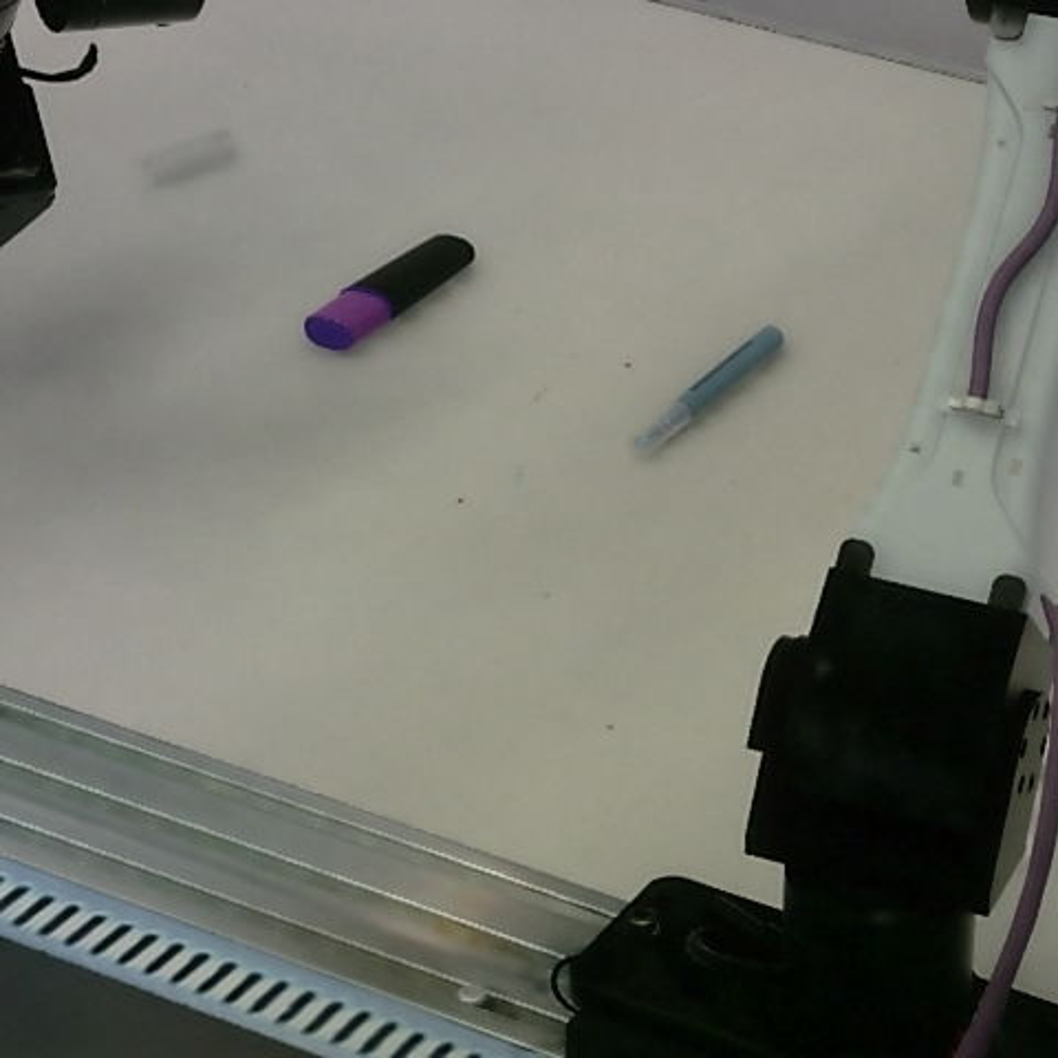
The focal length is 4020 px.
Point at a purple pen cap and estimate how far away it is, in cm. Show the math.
Position in the image: (364, 309)
Endpoints: (313, 343), (378, 300)
Apparent span = sqrt((378 - 313)**2 + (343 - 300)**2) = 78 px
Physical span ~ 3.5 cm
Distance = focal length * physical span / apparent span = 4020 * 3.5 / 78 = 180.4 cm
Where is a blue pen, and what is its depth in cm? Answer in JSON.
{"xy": [717, 378], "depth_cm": 172.6}
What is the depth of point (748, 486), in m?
1.669
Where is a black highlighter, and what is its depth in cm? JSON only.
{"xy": [439, 256], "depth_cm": 180.8}
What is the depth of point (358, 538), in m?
1.619
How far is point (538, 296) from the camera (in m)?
1.810
